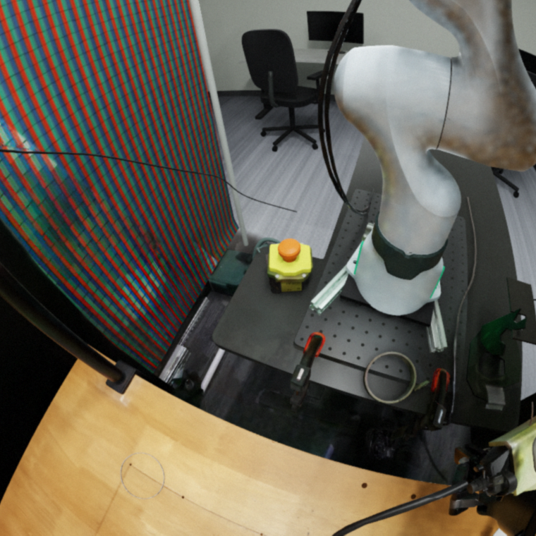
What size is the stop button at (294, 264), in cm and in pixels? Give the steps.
Real size ~ 8.4 cm
Edges: (267, 267), (312, 263)
Apparent size = sqrt((312 - 267)**2 + (267 - 263)**2) = 45 px
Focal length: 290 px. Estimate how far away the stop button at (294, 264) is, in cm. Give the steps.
Distance = focal length * real size / apparent size = 290 * 8.4 / 45 = 54.1 cm
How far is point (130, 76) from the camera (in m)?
0.701
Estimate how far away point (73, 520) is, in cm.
29.2
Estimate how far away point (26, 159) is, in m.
0.500
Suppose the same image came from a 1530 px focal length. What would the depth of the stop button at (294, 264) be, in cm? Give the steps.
Distance = focal length * real size / apparent size = 1530 * 8.4 / 45 = 285.6 cm
